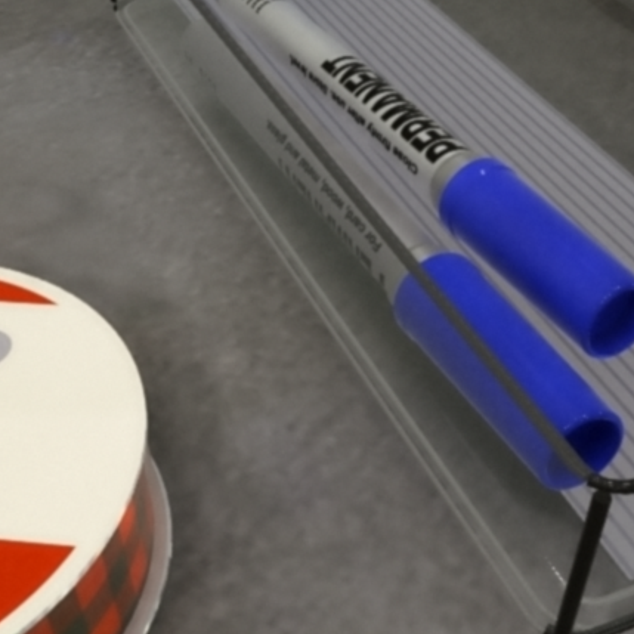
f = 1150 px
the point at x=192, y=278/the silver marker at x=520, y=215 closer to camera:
the silver marker at x=520, y=215
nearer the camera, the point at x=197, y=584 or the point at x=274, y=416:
the point at x=197, y=584
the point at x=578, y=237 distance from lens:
8 inches
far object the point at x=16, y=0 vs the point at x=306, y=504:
the point at x=16, y=0
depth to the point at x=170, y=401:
9 inches
